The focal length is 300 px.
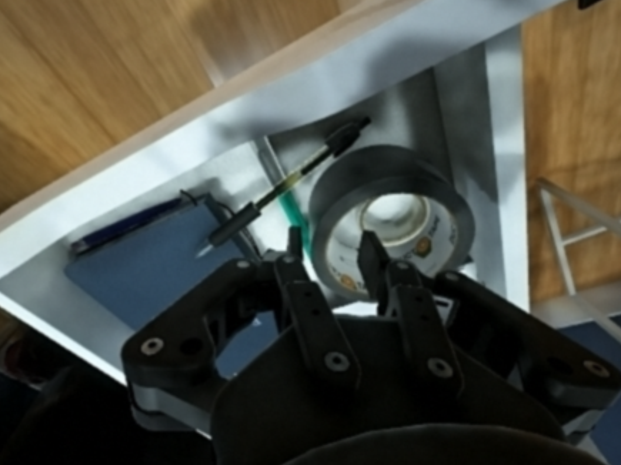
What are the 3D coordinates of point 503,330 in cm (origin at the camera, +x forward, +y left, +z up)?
(10.6, -6.3, -3.3)

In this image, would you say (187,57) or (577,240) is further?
(577,240)

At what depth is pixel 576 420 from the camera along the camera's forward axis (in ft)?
0.28

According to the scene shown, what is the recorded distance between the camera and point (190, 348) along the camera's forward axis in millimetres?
79

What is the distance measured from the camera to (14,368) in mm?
918

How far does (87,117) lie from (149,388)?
78.0cm

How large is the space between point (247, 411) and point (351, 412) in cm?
2.3

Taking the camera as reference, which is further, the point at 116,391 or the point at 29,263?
the point at 116,391

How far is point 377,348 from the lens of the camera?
87mm

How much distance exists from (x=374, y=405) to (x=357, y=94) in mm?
87

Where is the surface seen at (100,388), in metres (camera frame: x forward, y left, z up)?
(0.988, 0.742, -0.546)

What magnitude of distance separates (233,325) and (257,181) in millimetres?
120

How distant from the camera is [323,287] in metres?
0.28

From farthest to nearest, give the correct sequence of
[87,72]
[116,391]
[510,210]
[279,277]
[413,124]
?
1. [116,391]
2. [87,72]
3. [413,124]
4. [510,210]
5. [279,277]

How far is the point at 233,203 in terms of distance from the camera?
21.9cm

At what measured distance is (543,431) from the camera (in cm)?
7.1

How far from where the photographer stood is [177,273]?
218 millimetres
